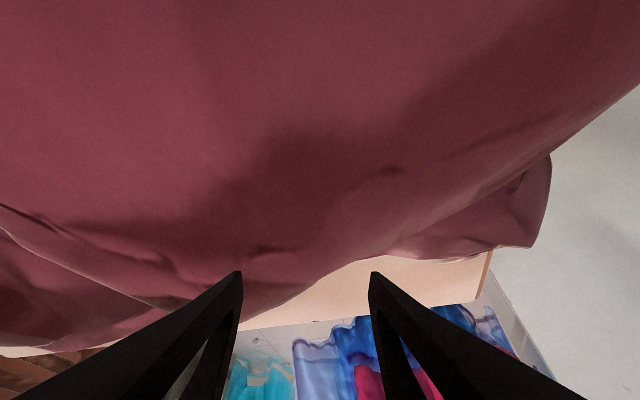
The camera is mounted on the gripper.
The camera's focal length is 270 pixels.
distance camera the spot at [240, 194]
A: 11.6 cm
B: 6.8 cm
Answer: A
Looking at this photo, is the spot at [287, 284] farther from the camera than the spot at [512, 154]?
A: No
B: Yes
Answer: B
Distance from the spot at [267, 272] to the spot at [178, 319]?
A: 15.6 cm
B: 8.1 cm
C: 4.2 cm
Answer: B
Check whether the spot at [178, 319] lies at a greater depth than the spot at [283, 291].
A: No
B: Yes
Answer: A
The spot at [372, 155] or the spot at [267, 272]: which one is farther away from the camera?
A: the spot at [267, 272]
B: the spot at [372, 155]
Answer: A
